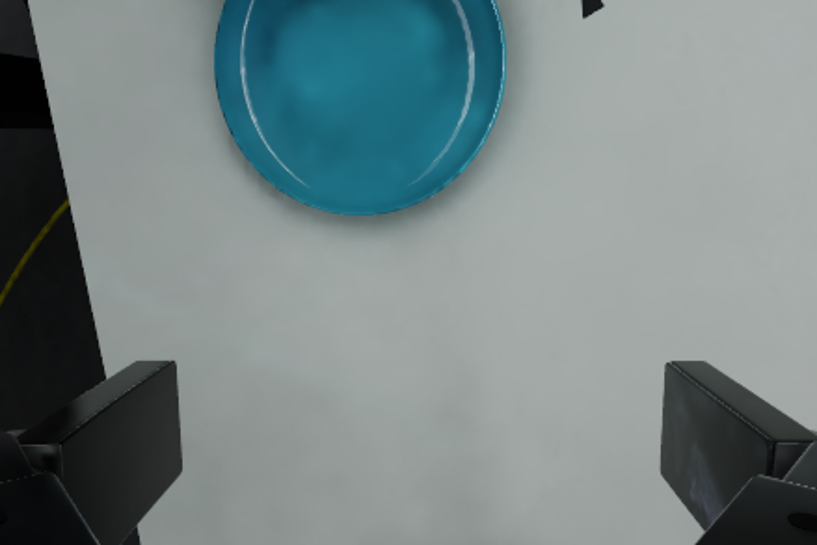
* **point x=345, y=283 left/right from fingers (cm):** 3.2 left
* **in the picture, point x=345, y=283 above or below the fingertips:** above
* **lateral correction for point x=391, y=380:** left
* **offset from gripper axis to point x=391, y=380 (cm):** 1.5 left, 3.5 down
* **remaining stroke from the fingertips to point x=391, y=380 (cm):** 11.7
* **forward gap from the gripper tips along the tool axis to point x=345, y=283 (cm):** 11.7
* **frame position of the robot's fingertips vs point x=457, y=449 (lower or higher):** higher
